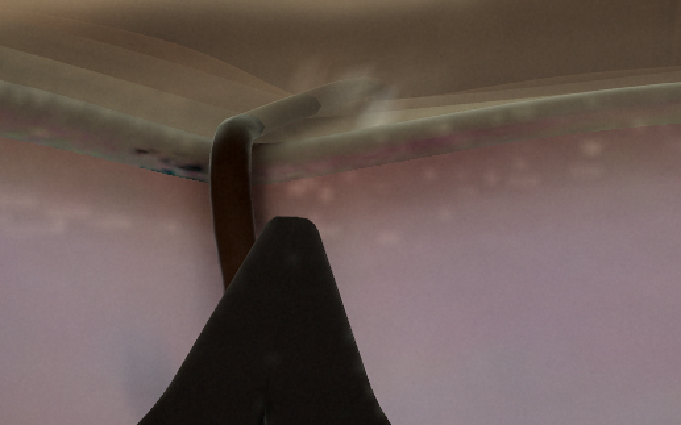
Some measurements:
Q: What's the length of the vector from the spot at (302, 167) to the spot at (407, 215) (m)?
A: 0.02 m
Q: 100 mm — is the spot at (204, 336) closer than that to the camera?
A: yes
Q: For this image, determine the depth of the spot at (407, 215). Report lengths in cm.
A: 14 cm
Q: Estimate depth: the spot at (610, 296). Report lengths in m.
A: 0.14 m
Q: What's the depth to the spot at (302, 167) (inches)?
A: 6 in
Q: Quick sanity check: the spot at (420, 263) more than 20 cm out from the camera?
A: no
